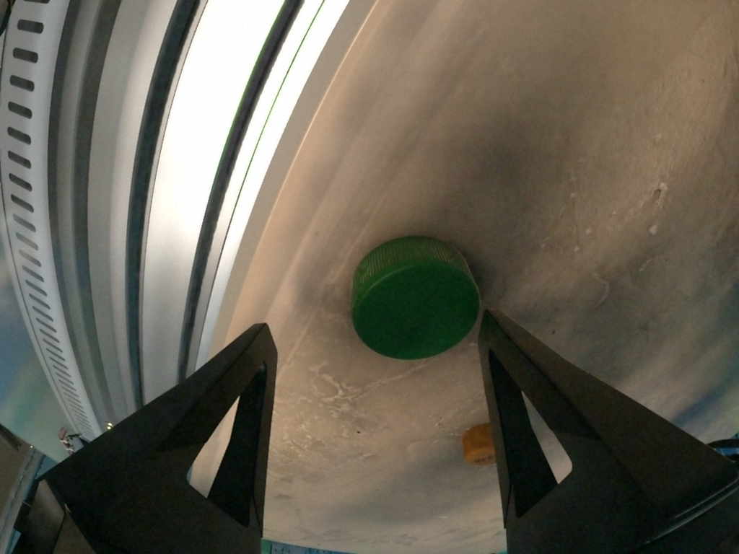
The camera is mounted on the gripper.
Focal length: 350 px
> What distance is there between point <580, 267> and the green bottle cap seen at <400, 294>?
7cm.
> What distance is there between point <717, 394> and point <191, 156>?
41cm.
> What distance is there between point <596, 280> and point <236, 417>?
13cm.
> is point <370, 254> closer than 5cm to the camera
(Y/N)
N.
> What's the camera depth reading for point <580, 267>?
11cm.
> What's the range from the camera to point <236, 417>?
9cm.
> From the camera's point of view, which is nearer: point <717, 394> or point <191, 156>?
Point <191, 156>.
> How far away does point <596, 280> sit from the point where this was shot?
11cm.
